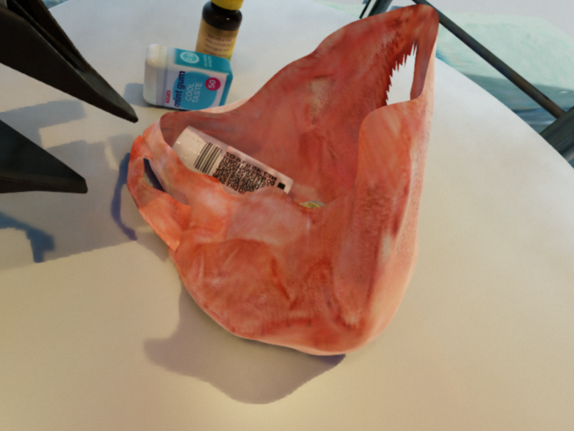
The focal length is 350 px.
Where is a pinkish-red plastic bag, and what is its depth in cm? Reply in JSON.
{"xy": [251, 250], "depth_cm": 22.0}
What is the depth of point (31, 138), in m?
0.33
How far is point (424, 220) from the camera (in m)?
0.41
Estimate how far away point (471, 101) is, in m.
0.66
